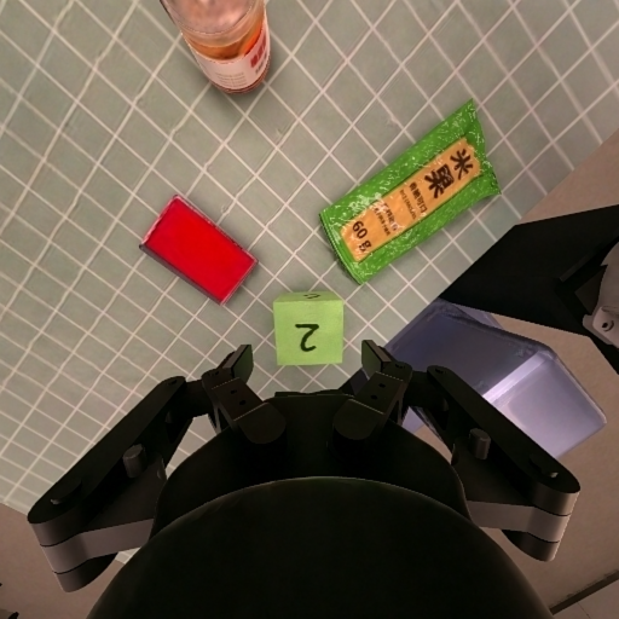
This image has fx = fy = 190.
Q: Depth to point column 519, row 5, please.
A: 197 millimetres
Q: I want the one farther from the camera, point column 586, row 345 or the clear jar at column 230, row 74.
A: Point column 586, row 345
Q: What's the distance from my viewpoint to point column 449, row 113?
A: 216 millimetres
Q: Does the green numbered die at column 312, row 331 fall at a range of less than 100 millimetres from the camera? Write 1 for yes and 0 for no.
A: 0
Q: Point column 23, row 79 or point column 591, row 189, which one's closer?
A: Point column 23, row 79
Q: Tell me the distance from the viewpoint to point column 493, row 381.
A: 277 millimetres
Q: What depth does the camera see point column 406, row 358 at?
A: 433 millimetres
Q: I'd like to know the distance between the green numbered die at column 312, row 331 and the clear jar at column 230, row 74.
A: 263 millimetres
